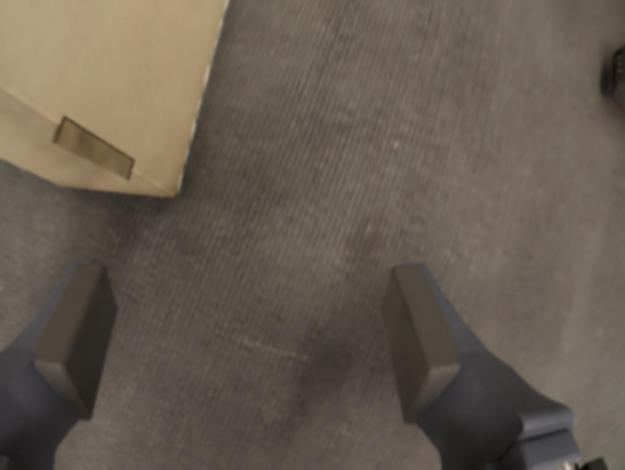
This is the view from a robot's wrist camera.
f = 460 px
Am I right that point (99, 160) is closer to the camera than point (479, 49), or not?
Answer:
yes
Tell me how far into the scene point (85, 37) sits, measured from the camera. [m]
Answer:
about 0.079 m
camera to point (497, 44) distance pls
[m]
Answer:
about 0.201 m
Work out whether point (449, 420) or point (214, 127) is the more distant one.
Answer:
point (214, 127)
In this picture, how far from the camera is point (489, 94)? [m]
Answer:
about 0.198 m
Give me the direct distance from point (214, 127) to point (479, 49). [m]
Answer:
about 0.132 m
Checking: how far is point (497, 44) from point (489, 94)? [m]
Answer:
about 0.029 m
